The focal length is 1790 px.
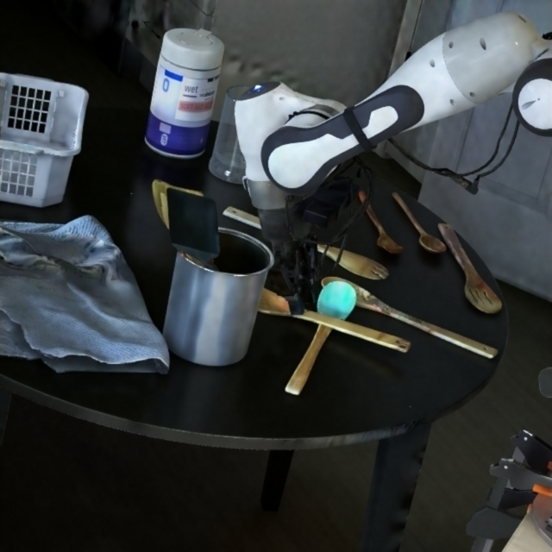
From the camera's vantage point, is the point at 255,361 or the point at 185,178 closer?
the point at 255,361

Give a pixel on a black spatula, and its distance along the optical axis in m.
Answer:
(185, 208), 2.445 m

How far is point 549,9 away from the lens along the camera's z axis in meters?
4.343

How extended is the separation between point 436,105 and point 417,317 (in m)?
0.506

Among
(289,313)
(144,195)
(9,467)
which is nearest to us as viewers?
(289,313)

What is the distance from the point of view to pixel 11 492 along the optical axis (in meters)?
3.490

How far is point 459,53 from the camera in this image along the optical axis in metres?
2.407

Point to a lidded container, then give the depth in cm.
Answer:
(173, 88), 311.6 cm

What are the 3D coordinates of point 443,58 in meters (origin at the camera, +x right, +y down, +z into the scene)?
(0.227, -0.295, 2.421)

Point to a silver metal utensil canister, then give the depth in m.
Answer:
(222,299), 2.536 m

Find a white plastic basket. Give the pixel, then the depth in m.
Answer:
(32,161), 3.043 m

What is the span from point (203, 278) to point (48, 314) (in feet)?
0.792

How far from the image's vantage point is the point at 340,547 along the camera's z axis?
355.3cm

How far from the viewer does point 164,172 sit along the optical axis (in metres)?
3.119

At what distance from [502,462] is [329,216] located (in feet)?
1.421

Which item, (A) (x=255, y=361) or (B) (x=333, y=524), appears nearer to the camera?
(A) (x=255, y=361)

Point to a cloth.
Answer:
(60, 305)

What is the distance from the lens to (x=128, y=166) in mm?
3110

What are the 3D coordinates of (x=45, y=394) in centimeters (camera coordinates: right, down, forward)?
(-31.5, 16.2, 244.2)

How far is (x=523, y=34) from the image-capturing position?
7.820 ft

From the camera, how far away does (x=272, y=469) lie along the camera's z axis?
355.1cm

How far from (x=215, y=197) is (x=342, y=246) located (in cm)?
48.5

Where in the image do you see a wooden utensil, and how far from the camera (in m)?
(272, 301), 2.782 m
